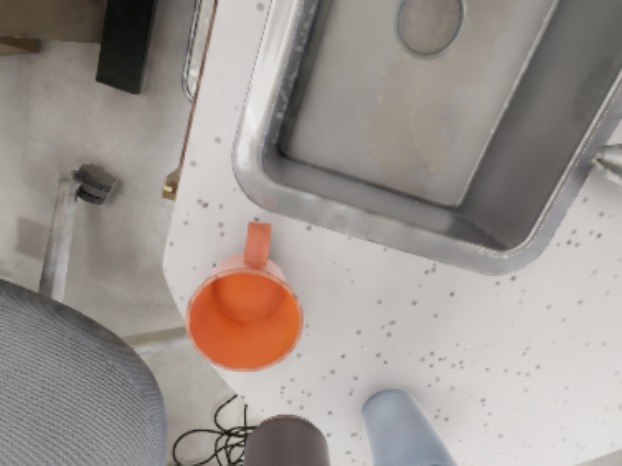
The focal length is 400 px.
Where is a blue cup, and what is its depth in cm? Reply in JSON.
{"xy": [385, 430], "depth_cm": 23.5}
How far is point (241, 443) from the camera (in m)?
1.014
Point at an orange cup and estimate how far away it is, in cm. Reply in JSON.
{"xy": [263, 323], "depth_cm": 23.5}
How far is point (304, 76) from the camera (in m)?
0.253
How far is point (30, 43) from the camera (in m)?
0.646
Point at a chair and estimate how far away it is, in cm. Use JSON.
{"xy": [10, 415], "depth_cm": 37.4}
